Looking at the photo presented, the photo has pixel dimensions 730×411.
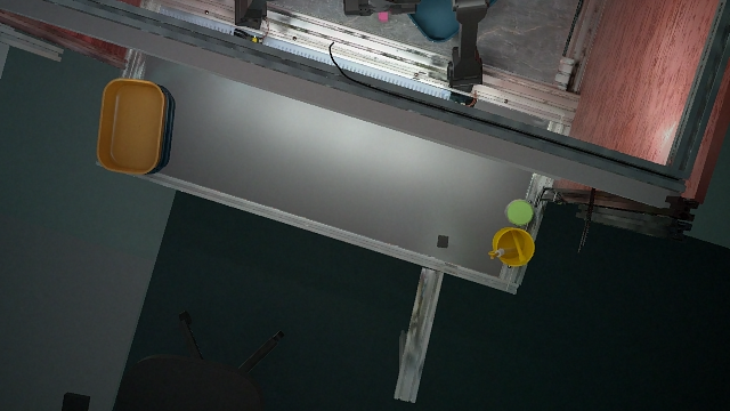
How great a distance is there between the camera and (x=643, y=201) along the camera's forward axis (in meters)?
1.097

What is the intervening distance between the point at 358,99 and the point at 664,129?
1.767 feet

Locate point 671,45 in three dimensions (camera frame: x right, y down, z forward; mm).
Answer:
(562, -294, 1328)

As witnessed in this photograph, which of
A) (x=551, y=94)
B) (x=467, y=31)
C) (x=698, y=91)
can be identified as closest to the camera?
(x=698, y=91)

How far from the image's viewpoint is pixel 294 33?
2.005 m

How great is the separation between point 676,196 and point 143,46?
836 millimetres

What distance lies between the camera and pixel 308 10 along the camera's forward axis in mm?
2001

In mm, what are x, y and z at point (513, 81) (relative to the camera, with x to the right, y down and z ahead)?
(408, -339, 1986)

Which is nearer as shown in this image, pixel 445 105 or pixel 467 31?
pixel 445 105

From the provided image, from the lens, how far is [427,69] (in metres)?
1.991

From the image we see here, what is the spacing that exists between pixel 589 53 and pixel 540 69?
0.170m

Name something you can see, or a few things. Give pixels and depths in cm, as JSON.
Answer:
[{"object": "orange tub", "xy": [118, 146], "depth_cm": 195.7}, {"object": "round green container", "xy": [513, 211], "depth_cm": 194.1}]

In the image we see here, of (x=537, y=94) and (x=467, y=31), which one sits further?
(x=537, y=94)

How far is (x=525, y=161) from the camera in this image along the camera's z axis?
110.3 centimetres

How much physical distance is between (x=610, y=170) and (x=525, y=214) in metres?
0.894

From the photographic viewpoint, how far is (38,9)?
3.707ft

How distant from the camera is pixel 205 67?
3.678 feet

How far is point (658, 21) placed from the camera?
1448 millimetres
